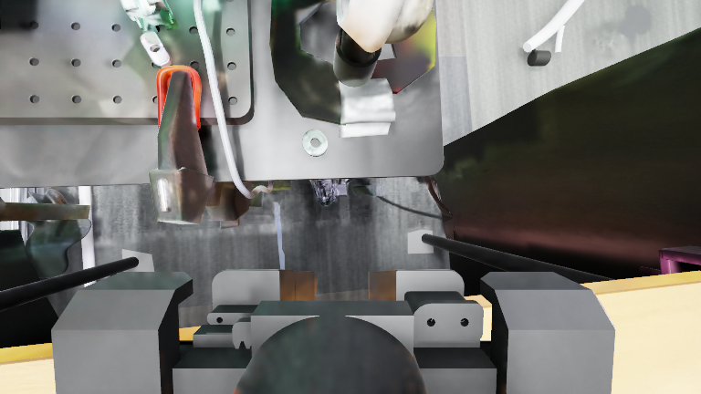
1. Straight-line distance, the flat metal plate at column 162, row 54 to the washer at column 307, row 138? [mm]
112 mm
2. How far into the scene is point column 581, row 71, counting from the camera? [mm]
1202 mm
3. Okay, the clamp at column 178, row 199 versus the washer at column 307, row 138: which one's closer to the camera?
the clamp
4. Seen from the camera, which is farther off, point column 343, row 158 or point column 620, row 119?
point column 620, row 119
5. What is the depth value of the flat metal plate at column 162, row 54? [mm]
191 mm
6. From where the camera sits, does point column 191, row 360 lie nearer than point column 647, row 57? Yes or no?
yes
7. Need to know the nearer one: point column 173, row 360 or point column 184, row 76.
point column 173, row 360
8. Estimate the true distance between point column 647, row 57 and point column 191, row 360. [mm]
576 mm
